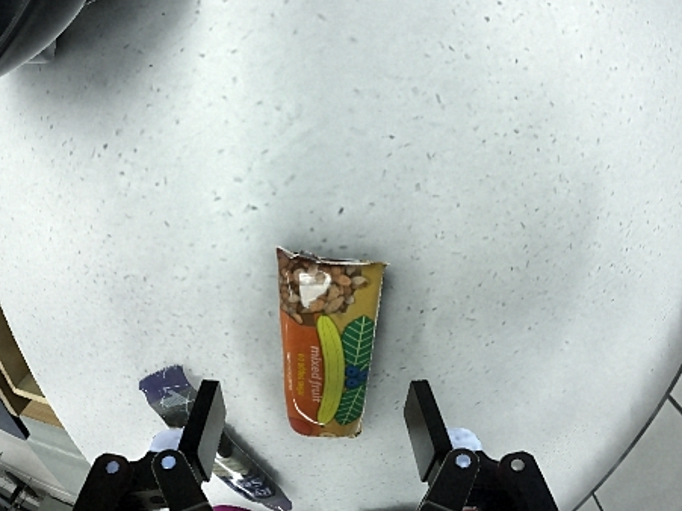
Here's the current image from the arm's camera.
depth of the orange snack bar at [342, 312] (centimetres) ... 13
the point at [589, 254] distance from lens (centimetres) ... 16
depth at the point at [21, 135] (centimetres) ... 11
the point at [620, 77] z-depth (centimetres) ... 12
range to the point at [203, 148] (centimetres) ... 13
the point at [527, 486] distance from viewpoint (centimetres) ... 7
